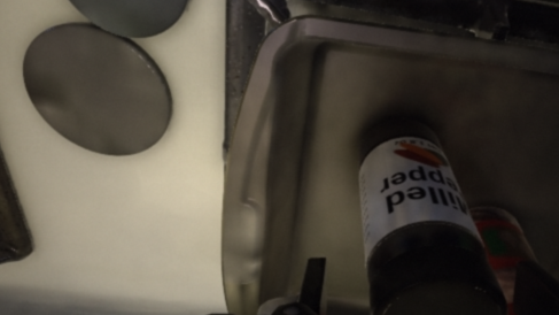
<question>what's the side-to-side gap from the fingers to the surface at (142, 314)
Measure in cm.</question>
<answer>19.6 to the left</answer>
<question>how far ahead along the gripper direction is the burner cap at (107, 107)
Measure in cm. Number only.</question>
<answer>8.0</answer>
<question>what's the in-plane offset to the burner cap at (107, 107) from the tool tip's line
Measure in cm.</question>
<answer>16.5 to the left, 6.3 up</answer>
<question>State the lateral offset of the surface at (78, 146) with respect to the gripper tips. Measure in cm.</question>
<answer>19.6 to the left</answer>
<question>Advance the TCP 23 cm along its approach direction: would it remain short of the surface at (142, 314)?</question>
<answer>no</answer>
<question>How much up-down offset separates the surface at (142, 314) from the TCP's approach line in the tool frame? Measure in cm.</question>
<answer>10.9 down</answer>
<question>As seen by the hand camera, should the hand move up or down to line up on the surface at (78, 146)?</question>
<answer>up</answer>
<question>How far ahead of the fingertips, along the gripper's axis, is the surface at (78, 146)? Measure in cm. Number only.</question>
<answer>9.8</answer>
